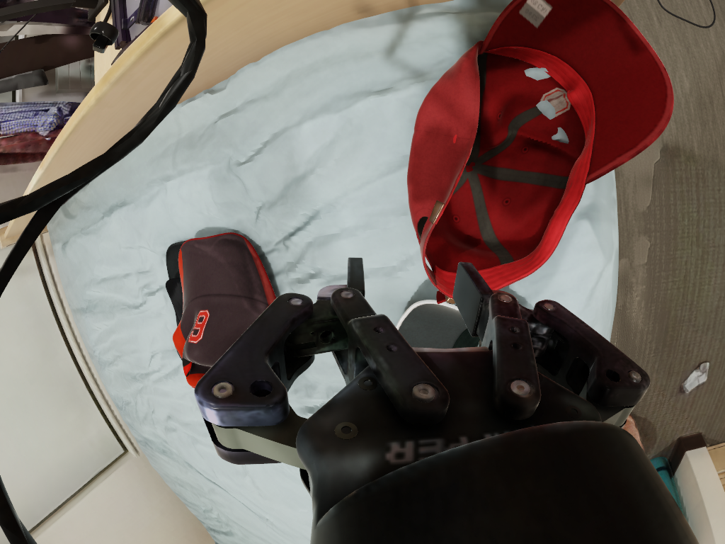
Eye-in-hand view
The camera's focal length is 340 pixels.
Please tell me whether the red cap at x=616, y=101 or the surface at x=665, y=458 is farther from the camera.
The surface at x=665, y=458
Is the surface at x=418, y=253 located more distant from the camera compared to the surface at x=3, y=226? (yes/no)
No
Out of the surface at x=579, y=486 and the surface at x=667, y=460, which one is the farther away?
The surface at x=667, y=460
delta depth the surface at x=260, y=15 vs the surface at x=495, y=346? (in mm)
129 millimetres
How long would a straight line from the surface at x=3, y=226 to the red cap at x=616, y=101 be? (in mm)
1881 millimetres
